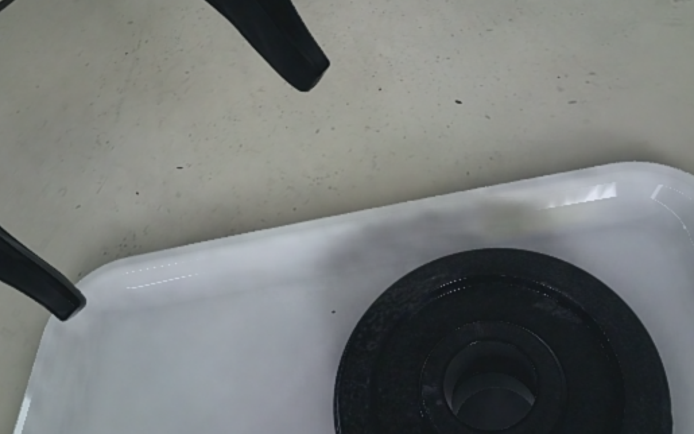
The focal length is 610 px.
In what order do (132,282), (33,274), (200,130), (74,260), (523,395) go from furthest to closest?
(200,130)
(74,260)
(132,282)
(523,395)
(33,274)

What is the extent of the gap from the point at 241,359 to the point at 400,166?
107mm

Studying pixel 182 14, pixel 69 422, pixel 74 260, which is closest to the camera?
pixel 69 422

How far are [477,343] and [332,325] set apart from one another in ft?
0.223

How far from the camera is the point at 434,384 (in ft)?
0.563

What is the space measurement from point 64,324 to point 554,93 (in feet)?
0.762

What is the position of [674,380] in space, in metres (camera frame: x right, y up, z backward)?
(0.100, -0.050, -0.181)

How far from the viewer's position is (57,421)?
0.234 metres

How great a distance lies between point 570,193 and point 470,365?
79 millimetres

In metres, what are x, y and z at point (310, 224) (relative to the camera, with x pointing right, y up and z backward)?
(-0.015, -0.003, -0.246)

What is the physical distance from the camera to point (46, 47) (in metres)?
0.423

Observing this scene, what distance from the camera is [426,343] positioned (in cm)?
18.4

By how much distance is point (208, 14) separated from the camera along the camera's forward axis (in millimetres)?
390

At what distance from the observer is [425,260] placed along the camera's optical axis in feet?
0.762

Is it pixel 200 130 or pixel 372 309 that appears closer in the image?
pixel 372 309

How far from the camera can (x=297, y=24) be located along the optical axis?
7.04 inches

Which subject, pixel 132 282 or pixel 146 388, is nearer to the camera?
pixel 146 388

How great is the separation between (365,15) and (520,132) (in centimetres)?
12.9

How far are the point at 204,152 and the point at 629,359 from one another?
22.5cm

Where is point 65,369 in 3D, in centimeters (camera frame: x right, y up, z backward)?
(-11.2, -6.1, -24.6)

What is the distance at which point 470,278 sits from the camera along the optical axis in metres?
0.189

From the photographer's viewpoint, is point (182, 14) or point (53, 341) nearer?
point (53, 341)

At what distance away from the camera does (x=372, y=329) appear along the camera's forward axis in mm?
188
